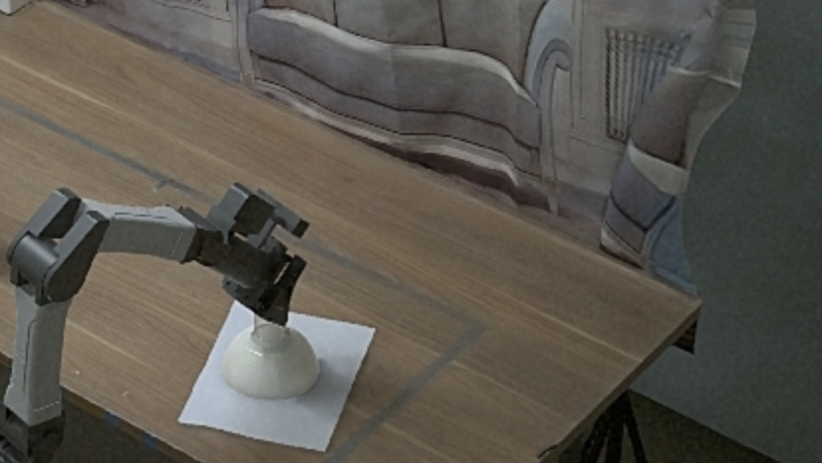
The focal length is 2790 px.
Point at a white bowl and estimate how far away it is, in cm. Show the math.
Position in the image: (251, 354)
Edge pixels: (222, 363), (317, 363)
Size in the image = 317 - 222 = 95 px
True size ≈ 13.6 cm
Depth = focal length × true size / size in the image = 2790 × 13.6 / 95 = 399.4 cm
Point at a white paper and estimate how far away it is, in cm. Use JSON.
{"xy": [308, 426], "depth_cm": 392.2}
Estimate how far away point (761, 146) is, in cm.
483.1
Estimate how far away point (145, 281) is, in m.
4.191
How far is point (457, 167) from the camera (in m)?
4.386
